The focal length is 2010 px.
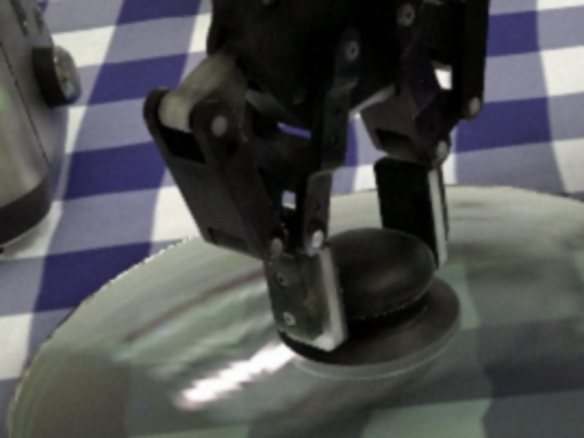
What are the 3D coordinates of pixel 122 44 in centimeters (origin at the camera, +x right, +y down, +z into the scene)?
(-8.0, -8.2, 95.0)

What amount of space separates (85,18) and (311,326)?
407 millimetres

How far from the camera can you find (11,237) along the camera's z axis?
2.565 ft

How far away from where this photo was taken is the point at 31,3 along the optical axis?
83.4 centimetres

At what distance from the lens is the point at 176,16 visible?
970 millimetres

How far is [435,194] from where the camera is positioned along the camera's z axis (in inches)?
25.24

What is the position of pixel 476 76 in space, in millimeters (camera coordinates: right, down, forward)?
(59, -45, 640)

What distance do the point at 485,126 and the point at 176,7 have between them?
0.710 ft

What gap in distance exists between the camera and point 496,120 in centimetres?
82.7

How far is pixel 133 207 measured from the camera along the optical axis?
31.78 inches

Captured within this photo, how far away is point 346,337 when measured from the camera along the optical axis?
622mm

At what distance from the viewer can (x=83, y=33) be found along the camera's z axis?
96.8cm

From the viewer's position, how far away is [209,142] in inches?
21.74

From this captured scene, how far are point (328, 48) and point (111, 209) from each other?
0.252 meters

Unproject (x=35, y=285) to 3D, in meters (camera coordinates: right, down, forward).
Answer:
(-0.097, 0.025, 0.764)
